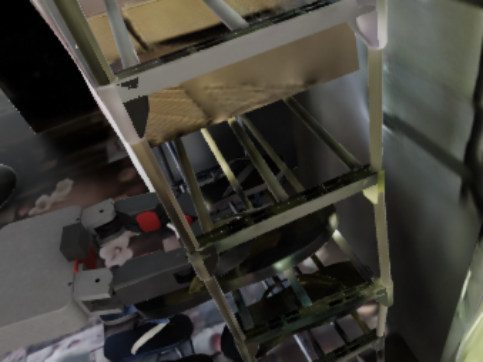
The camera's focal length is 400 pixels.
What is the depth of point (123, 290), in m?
0.460
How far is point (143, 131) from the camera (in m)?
0.279
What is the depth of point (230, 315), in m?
0.450
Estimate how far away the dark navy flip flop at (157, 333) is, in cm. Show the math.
Actual size ≈ 23.5 cm
Edge pixels: (102, 349), (193, 324)
Size in the image = √((193 - 102)² + (349 - 324)²) = 94 px
Distance = focal length · actual size / size in the image = 400 · 23.5 / 94 = 100.0 cm
